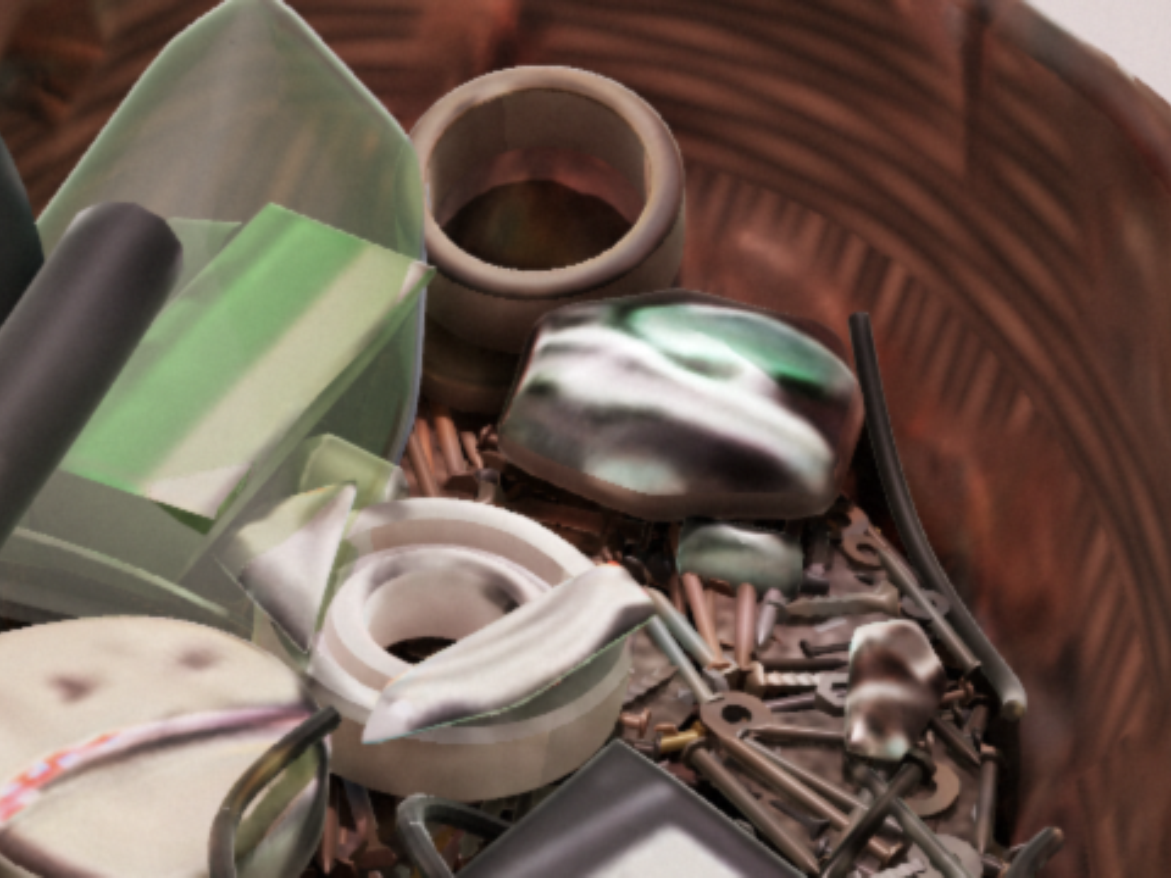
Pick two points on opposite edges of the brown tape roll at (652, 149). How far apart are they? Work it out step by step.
Actual span ≈ 3.8 cm
Edges: (424, 219), (685, 193)
Span in the image = sqrt((685 - 424)^2 + (219 - 193)^2) = 262 px
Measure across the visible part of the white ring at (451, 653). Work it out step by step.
Actual span ≈ 5.4 cm
Edges: (239, 576), (619, 715)
Span in the image = sqrt((619 - 239)^2 + (715 - 576)^2) = 405 px
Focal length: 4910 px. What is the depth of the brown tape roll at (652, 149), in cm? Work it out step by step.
Depth = focal length * actual span / span in the image = 4910 * 3.8 / 262 = 71.2 cm
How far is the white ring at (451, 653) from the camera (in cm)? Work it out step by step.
Depth = focal length * actual span / span in the image = 4910 * 5.4 / 405 = 65.5 cm
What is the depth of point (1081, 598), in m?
0.684
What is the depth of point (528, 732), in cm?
65.0
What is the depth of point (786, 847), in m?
0.656
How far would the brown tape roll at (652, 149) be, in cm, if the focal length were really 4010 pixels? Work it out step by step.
Depth = focal length * actual span / span in the image = 4010 * 3.8 / 262 = 58.2 cm
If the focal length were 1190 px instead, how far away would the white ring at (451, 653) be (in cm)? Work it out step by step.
Depth = focal length * actual span / span in the image = 1190 * 5.4 / 405 = 15.9 cm
